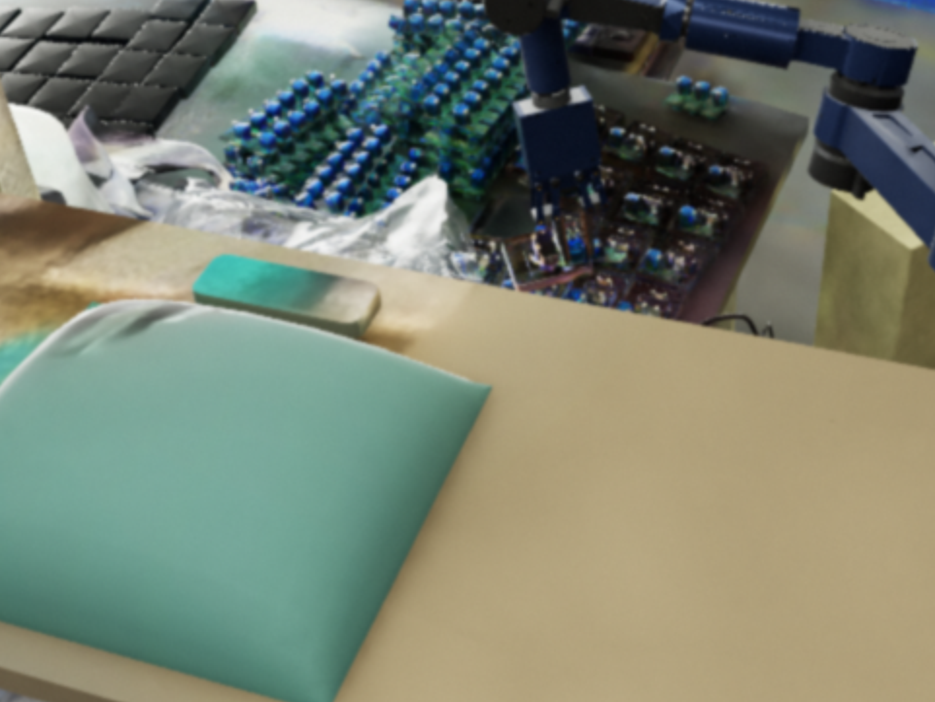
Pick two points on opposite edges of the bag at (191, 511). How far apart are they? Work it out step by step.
Actual span: about 25.7 cm
Opposite edges: (149, 663), (248, 313)
Span in pixels = sqrt((248 - 149)^2 + (663 - 313)^2) = 364 px
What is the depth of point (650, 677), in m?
0.89
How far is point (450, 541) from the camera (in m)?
0.97
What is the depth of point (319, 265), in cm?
121.0
